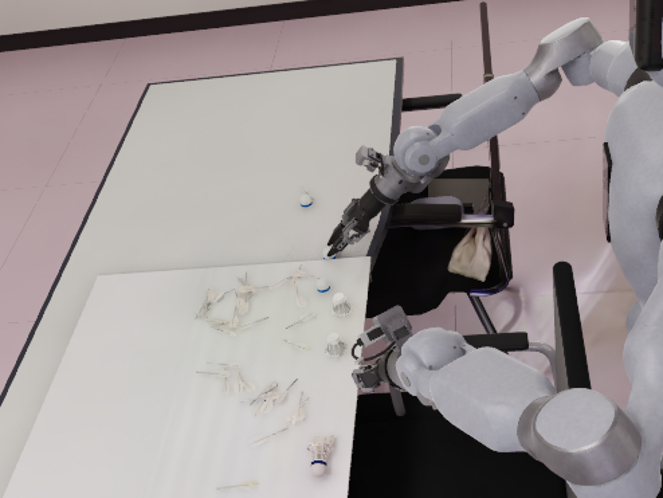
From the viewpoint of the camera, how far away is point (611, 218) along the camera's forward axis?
4.562 ft

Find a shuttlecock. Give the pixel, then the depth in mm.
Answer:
(324,443), 1620 mm

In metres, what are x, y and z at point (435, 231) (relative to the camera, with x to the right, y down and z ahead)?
(0.267, -0.045, 2.526)

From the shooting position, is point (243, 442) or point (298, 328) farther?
point (298, 328)

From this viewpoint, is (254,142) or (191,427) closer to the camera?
(191,427)

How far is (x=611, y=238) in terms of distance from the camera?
142.6cm

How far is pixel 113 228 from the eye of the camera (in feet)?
7.517

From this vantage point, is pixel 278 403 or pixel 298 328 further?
pixel 298 328

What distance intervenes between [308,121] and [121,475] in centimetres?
114.1

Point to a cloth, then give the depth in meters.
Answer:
(475, 263), 2.343 meters

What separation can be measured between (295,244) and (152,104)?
843 mm

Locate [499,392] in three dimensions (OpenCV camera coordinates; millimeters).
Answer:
(197, 168, 1149)

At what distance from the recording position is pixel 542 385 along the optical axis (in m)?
1.145

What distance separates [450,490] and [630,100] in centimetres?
85.4

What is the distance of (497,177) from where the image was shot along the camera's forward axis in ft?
7.266

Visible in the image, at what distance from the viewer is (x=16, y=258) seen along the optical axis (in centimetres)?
354.3

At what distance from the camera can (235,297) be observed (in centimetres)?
201.6

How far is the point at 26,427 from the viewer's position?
1.828 m

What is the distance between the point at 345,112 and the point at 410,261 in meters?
0.423
